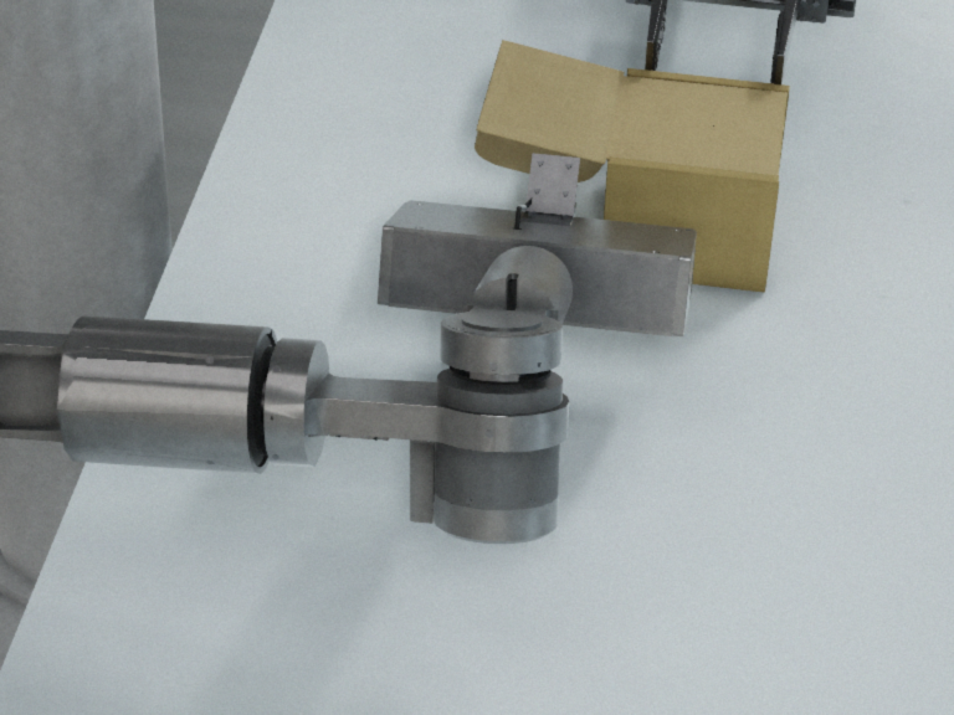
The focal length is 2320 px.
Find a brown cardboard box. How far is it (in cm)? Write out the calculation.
Position in the image: (723, 179)
Edge pixels: (475, 142), (778, 190)
Apparent size = √((778 - 475)² + (190 - 142)²) = 307 px
Physical size ≈ 17.9 cm
Distance = focal length · physical size / apparent size = 2320 · 17.9 / 307 = 135.3 cm
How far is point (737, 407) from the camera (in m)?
1.31
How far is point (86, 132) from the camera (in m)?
1.58
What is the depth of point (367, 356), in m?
1.34
